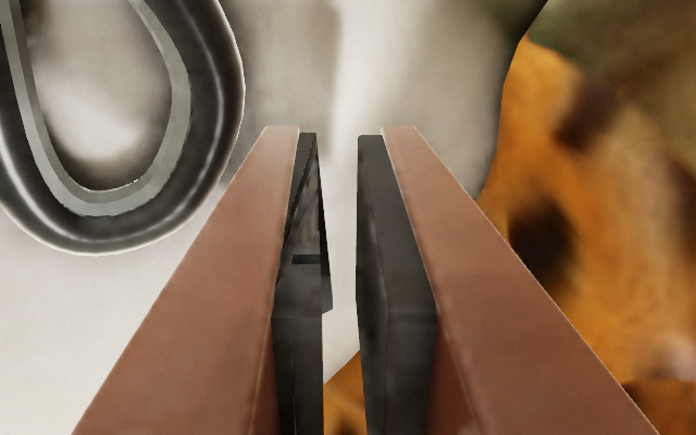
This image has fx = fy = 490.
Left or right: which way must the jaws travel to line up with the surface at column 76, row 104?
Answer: I'm going with left.
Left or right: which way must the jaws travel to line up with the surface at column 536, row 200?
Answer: I'm going with right.
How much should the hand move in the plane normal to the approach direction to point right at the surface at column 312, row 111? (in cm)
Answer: About 0.4 centimeters to the left and 1.0 centimeters up.
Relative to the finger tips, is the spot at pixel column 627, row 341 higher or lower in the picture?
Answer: In the picture, the spot at pixel column 627, row 341 appears lower than the finger tips.
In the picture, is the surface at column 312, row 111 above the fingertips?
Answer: Yes.
